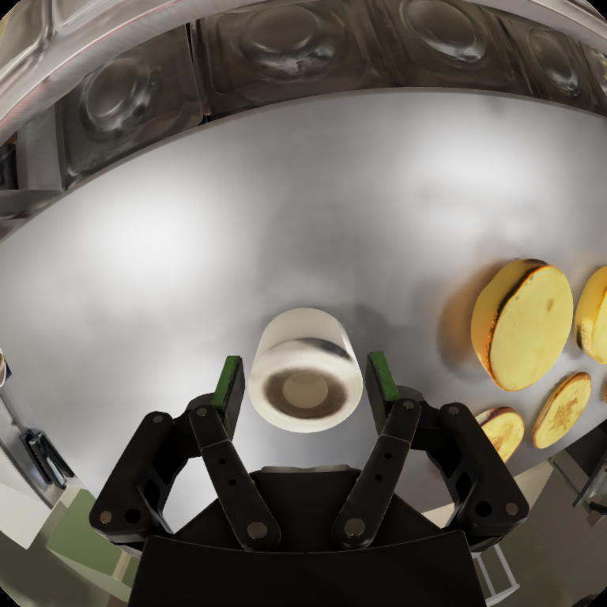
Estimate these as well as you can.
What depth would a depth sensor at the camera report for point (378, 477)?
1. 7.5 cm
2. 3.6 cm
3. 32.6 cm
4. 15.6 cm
1
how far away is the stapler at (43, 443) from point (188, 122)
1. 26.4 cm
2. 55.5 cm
2
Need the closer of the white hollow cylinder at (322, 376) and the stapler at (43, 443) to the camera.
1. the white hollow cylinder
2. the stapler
1
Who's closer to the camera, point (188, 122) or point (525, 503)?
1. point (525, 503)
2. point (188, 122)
1
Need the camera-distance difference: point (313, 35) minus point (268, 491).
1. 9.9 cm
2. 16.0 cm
1
